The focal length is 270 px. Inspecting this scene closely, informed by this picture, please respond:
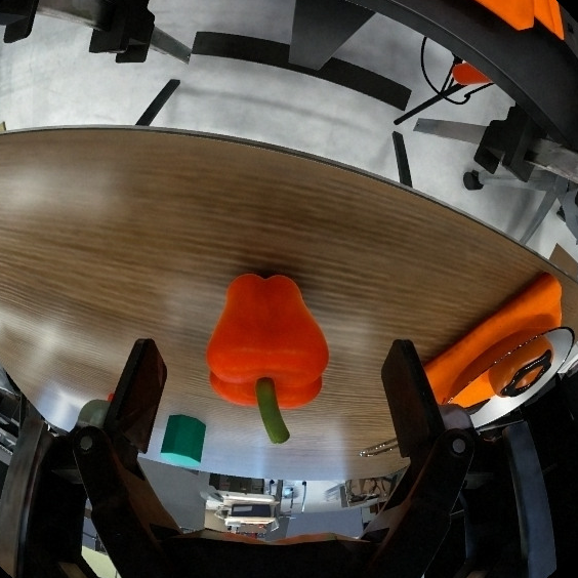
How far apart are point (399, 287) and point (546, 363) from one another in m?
0.14

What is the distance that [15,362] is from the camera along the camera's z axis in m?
0.19

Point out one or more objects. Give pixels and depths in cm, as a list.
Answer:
- green block [178,430]: 20.8 cm
- bell pepper [281,368]: 8.7 cm
- silver pan [494,412]: 19.4 cm

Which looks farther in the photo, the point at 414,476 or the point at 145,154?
the point at 145,154

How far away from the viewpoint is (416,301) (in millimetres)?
145

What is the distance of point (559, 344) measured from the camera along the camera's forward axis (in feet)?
0.47

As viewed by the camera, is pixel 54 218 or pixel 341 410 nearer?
pixel 54 218

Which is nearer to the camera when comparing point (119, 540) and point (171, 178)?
point (119, 540)

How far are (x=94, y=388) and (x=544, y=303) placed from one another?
374 millimetres

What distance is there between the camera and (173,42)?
0.15 metres

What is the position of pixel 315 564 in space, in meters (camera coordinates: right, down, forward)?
(0.006, 0.058, 0.037)

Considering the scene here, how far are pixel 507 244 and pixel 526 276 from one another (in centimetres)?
4.0

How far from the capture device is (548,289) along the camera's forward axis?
12.2 centimetres

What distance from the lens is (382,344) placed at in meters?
0.17

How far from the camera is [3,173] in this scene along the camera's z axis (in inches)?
3.24

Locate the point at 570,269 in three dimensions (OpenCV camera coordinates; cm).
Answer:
(134.4, -8.7, 80.7)

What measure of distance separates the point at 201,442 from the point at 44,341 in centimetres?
16.9

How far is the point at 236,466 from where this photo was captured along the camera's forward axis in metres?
0.33
